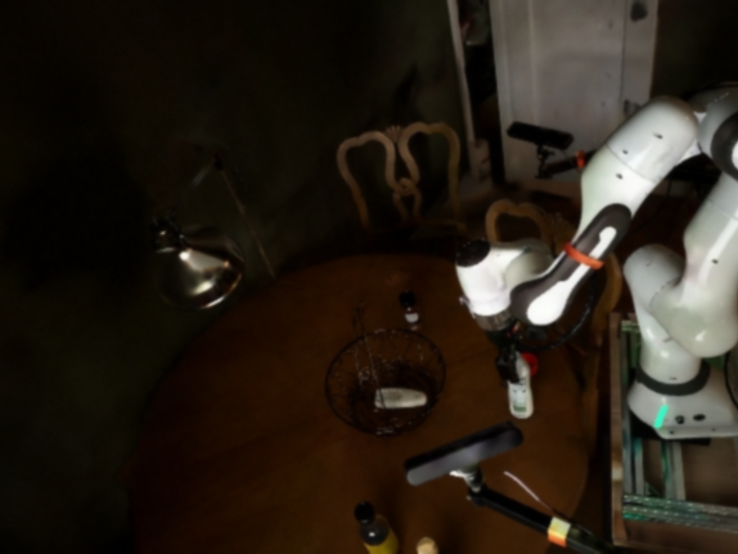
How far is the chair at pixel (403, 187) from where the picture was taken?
2.33 meters.

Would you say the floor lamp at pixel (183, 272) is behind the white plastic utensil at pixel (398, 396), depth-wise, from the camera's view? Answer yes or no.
No.

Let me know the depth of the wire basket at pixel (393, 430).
1.31 meters.

